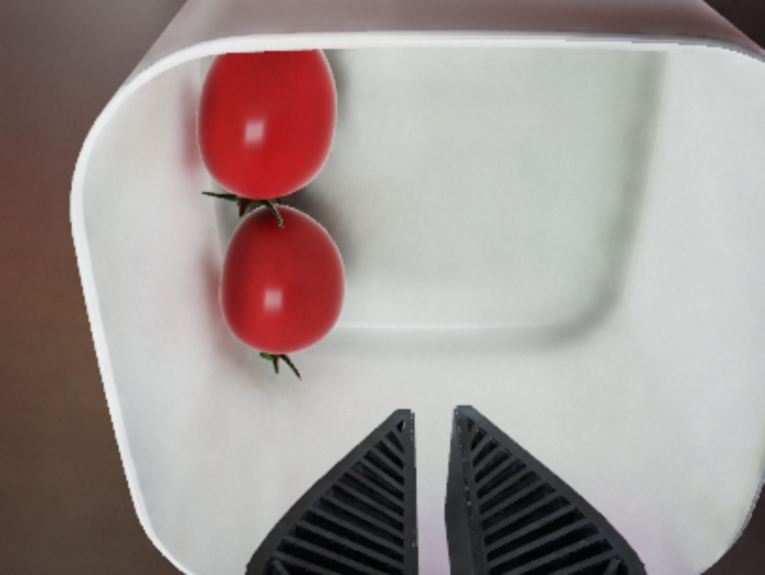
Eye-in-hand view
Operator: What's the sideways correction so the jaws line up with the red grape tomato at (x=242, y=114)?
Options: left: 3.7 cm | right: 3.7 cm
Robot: left: 3.7 cm
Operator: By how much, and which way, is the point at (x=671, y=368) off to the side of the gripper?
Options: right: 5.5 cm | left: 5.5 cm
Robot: right: 5.5 cm
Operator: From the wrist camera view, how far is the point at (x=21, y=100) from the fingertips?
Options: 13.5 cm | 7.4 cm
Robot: 13.5 cm
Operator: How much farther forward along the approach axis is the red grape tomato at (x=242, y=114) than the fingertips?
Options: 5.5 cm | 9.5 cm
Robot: 5.5 cm
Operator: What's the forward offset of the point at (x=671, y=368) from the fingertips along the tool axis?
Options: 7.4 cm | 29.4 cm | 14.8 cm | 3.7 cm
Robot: 3.7 cm
